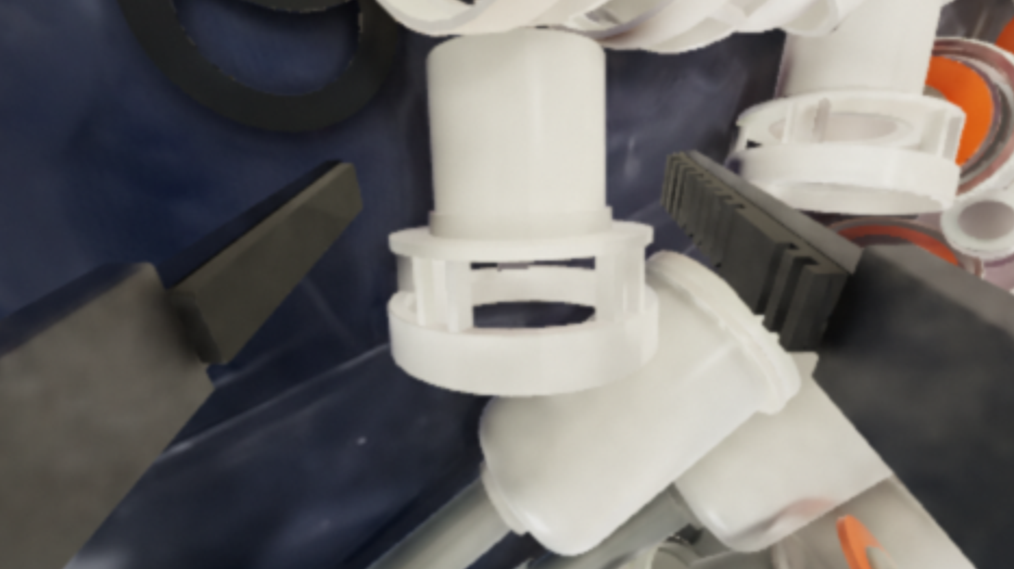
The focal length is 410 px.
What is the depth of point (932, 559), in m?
0.200
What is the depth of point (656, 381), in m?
0.153
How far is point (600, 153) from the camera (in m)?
0.114
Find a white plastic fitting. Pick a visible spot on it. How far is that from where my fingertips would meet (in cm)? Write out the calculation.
Where the fingertips would meet: at (511, 179), depth ≈ 9.9 cm
White plastic fitting: at (522, 81), depth ≈ 9.8 cm
Ahead = object depth − fingertip depth = 9.8 − 9.9 = -0.1 cm
Right of the fingertips ≈ 0.3 cm
Down from the fingertips ≈ -2.4 cm
Distance = √(ahead² + right² + down²) = √((-0.1)² + 0.3² + (-2.4)²) = 2.4 cm
